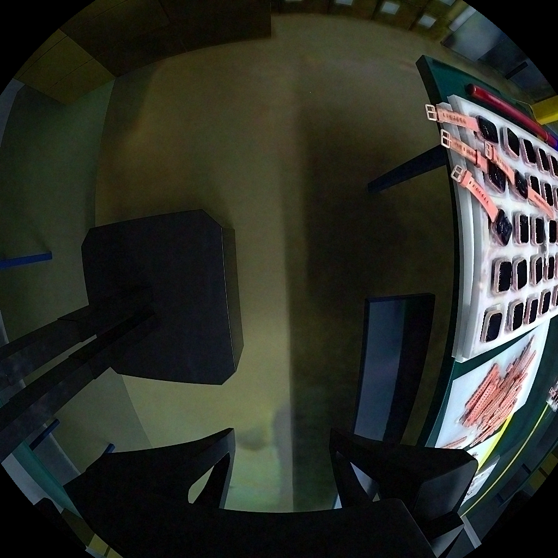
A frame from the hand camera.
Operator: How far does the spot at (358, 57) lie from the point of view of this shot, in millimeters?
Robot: around 730 mm
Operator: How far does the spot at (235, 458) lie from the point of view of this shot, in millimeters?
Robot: around 1129 mm
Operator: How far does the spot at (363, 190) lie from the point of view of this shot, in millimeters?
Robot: around 865 mm
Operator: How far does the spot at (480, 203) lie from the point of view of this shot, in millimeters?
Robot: around 188 mm
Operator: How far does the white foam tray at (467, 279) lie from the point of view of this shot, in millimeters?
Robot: around 223 mm
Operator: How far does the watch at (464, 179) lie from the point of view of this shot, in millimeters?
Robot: around 181 mm
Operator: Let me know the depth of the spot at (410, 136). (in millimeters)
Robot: around 813 mm
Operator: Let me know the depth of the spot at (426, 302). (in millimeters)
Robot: around 398 mm
